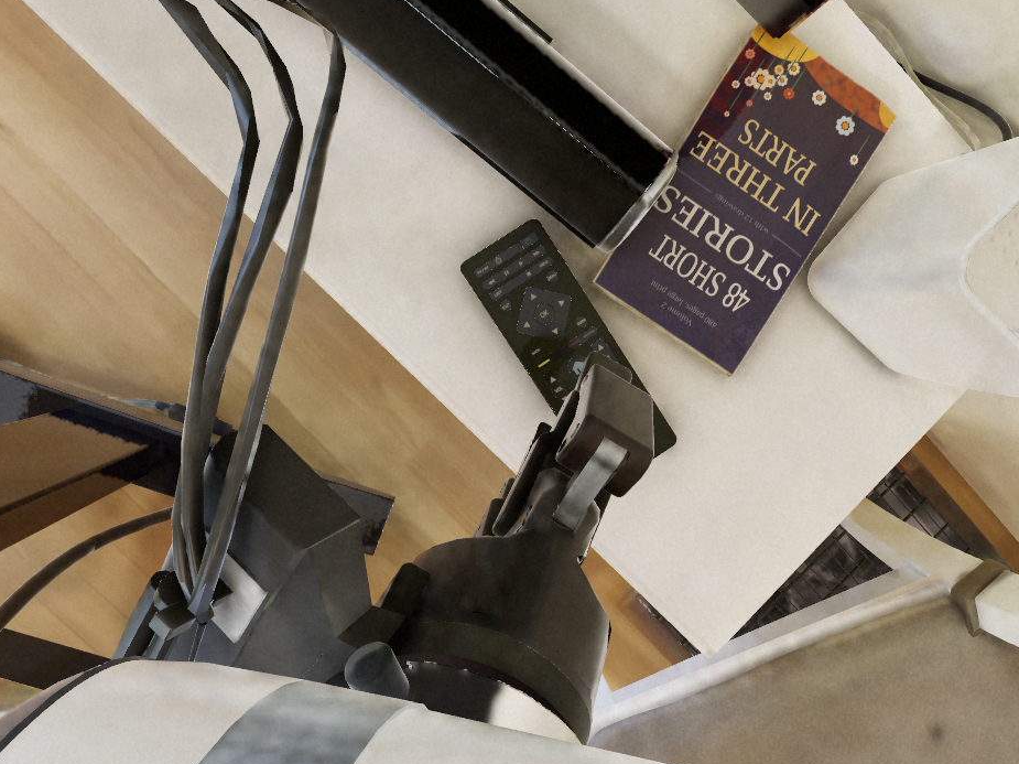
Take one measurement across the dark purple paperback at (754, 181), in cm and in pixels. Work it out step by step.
Physical span ≈ 19.1 cm
Endpoints: (659, 330), (830, 63)
Apparent span = √((830 − 659)² + (330 − 63)²) = 317 px
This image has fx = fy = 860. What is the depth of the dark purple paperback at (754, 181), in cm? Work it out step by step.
Depth = focal length × physical span / apparent span = 860 × 19.1 / 317 = 51.8 cm
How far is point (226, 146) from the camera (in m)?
0.498
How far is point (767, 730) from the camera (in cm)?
71.7
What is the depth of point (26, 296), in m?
1.059
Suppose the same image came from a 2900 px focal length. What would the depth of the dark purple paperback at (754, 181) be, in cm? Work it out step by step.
Depth = focal length × physical span / apparent span = 2900 × 19.1 / 317 = 174.7 cm
